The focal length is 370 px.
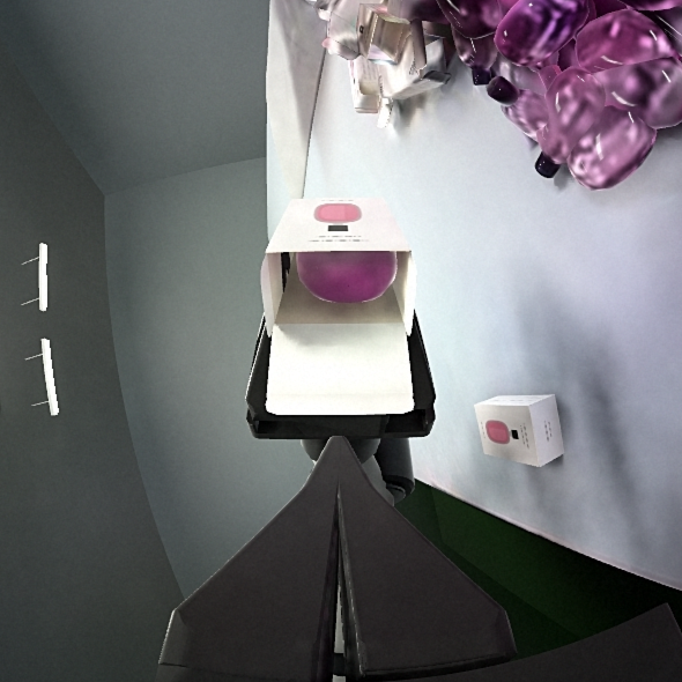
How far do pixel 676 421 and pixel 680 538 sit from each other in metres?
0.075

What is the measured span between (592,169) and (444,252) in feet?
0.702

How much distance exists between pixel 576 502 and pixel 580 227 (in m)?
0.201

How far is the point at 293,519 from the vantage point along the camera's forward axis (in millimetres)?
60

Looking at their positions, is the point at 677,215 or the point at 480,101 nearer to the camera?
the point at 677,215

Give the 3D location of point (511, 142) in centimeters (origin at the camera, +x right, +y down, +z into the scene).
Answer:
(12.2, -14.3, 22.0)

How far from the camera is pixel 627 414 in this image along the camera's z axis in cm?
17.6

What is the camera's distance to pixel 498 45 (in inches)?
5.50

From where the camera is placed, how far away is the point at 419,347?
0.162 m

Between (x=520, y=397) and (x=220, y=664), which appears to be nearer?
(x=220, y=664)

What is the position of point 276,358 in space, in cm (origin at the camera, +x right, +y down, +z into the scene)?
(-2.2, 0.6, 12.3)

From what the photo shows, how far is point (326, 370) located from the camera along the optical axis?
121 millimetres

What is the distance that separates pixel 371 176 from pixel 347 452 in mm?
476

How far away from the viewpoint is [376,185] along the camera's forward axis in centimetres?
48.1

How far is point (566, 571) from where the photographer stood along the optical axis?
1138mm

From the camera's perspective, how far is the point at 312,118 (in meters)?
0.689

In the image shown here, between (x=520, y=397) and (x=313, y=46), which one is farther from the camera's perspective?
(x=313, y=46)
